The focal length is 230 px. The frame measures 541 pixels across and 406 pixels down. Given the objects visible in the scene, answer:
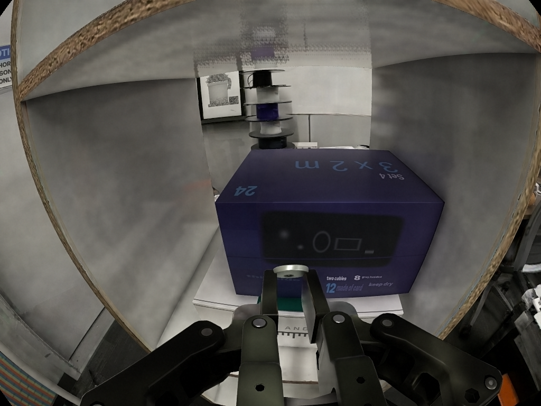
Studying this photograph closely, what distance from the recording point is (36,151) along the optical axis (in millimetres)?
93

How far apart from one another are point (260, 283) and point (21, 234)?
120.5 cm

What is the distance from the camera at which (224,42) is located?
11.7 cm

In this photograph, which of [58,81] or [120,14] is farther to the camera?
[58,81]

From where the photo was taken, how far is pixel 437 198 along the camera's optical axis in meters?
0.144

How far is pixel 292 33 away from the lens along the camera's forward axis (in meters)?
0.107

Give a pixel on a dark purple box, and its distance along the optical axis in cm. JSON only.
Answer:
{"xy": [362, 221], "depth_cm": 15.6}

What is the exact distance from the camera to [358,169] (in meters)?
0.202

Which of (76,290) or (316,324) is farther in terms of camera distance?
(76,290)

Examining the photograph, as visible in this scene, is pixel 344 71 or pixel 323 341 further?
pixel 344 71

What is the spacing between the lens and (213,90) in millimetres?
1067

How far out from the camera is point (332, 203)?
0.152 m

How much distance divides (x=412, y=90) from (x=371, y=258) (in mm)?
167

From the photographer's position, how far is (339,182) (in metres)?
0.179

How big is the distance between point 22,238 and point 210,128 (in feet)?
3.858

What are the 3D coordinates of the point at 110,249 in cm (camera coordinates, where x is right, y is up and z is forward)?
(-14.9, -4.3, 17.2)

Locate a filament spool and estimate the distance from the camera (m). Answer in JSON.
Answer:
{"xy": [269, 92], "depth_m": 0.831}

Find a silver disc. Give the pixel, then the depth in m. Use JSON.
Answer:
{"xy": [295, 271], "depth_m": 0.110}

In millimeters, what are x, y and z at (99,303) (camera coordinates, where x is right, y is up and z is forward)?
(-1079, -633, 1039)
